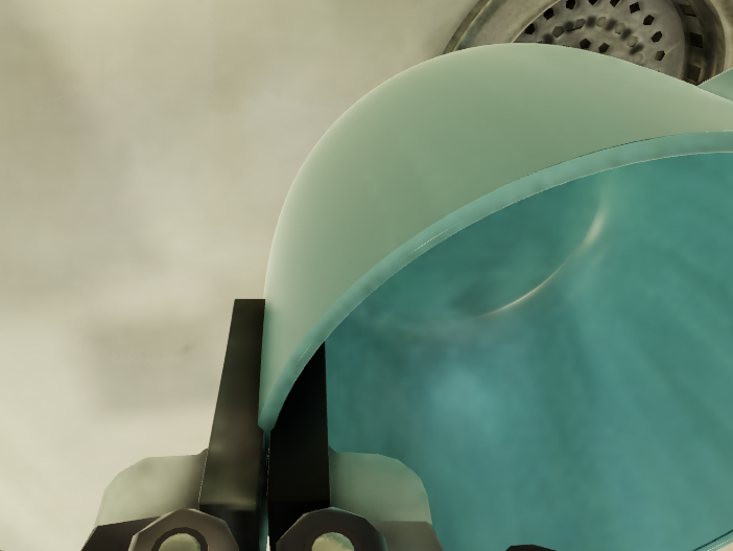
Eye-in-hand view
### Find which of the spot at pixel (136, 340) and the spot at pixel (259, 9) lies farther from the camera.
The spot at pixel (136, 340)

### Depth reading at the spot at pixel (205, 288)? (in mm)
227 millimeters

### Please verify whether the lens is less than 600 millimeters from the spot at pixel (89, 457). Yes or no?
Yes

